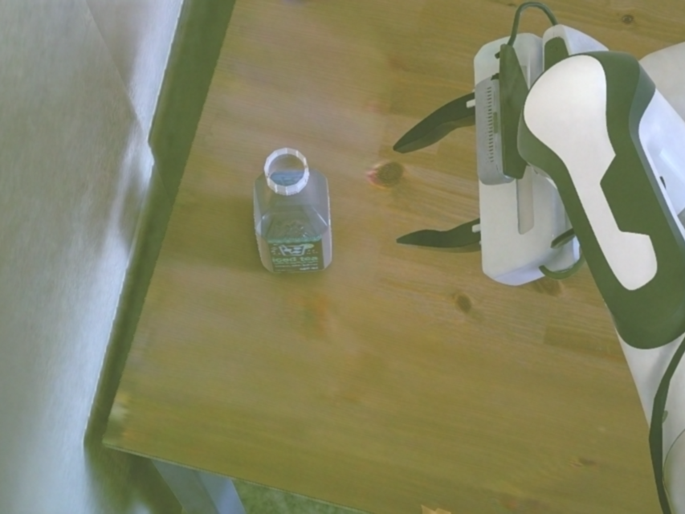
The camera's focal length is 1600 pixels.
(1) Compute the depth of the bottle at (283, 192) in camera coordinates. Use metres. Just the number.
Solution: 1.32
(2) Compute the depth of the spot at pixel (201, 20) in camera coordinates. Use metres. Just the number.
Solution: 1.71
(3) Compute the depth of the spot at pixel (616, 105) in camera coordinates. Use metres. Just the number.
Solution: 1.04
(4) Compute the depth of the spot at pixel (85, 161) in camera coordinates. Use metres. Just the number.
Solution: 1.29
(5) Compute the depth of the spot at pixel (315, 137) in camera coordinates. Use metres. Just the number.
Solution: 1.52
(6) Compute the depth of the spot at pixel (184, 352) in camera coordinates. Use metres. Just the number.
Solution: 1.46
(7) Estimate the distance from the camera to the spot at pixel (633, 115). Use metres. Just the number.
Solution: 1.04
(8) depth from camera for the spot at pixel (543, 119)
Use metres. Just the number.
Solution: 1.07
